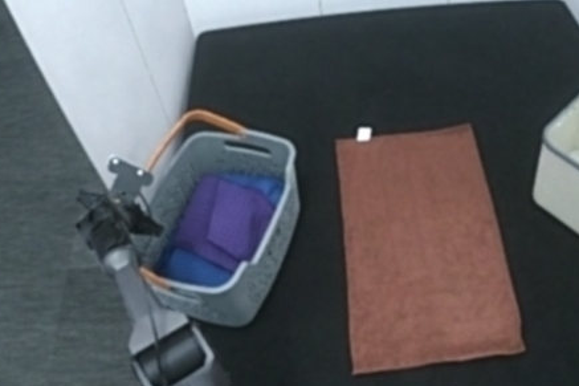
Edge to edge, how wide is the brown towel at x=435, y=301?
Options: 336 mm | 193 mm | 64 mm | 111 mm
336 mm

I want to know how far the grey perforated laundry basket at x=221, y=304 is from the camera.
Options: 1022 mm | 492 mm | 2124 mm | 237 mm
1022 mm

